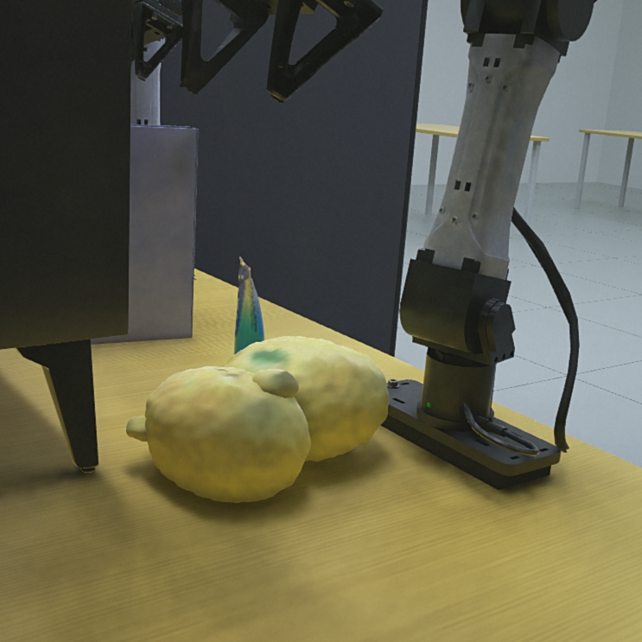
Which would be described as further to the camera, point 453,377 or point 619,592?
point 453,377

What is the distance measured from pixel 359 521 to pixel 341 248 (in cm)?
164.6

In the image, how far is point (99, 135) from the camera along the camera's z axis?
621mm

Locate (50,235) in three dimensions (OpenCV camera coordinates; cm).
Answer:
(-18.8, -5.9, 61.9)

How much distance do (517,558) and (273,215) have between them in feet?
5.191

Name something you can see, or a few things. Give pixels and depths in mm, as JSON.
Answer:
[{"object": "yellow plush toy", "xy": [195, 435], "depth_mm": 652}]

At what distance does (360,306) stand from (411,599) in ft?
5.934

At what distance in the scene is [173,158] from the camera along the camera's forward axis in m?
1.009

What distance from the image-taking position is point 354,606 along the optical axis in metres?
0.553

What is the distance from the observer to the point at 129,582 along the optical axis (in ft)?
1.840

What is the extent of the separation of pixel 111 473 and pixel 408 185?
177.7 cm

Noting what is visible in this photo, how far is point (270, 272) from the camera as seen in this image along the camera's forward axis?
7.094 ft

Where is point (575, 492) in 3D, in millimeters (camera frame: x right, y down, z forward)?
(209, 141, 733)

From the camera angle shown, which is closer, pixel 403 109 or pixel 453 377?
pixel 453 377

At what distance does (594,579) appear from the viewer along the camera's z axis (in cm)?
60.2

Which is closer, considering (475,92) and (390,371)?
(475,92)

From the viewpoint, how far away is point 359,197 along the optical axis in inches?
89.10

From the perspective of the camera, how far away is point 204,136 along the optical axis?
6.467 ft
